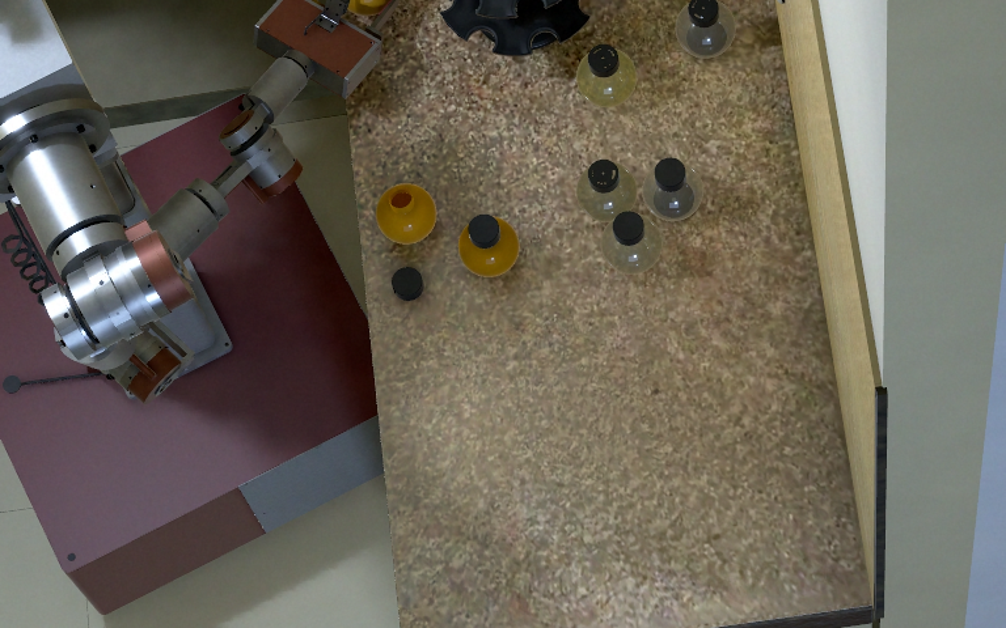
> How far should the jaws open to grab the orange spice jar at pixel (411, 208)?
0.3 ft.
> What is the distance between the pale yellow spice jar at pixel (618, 84) and the orange spice jar at pixel (411, 208), measured point to point?
1.1 ft.
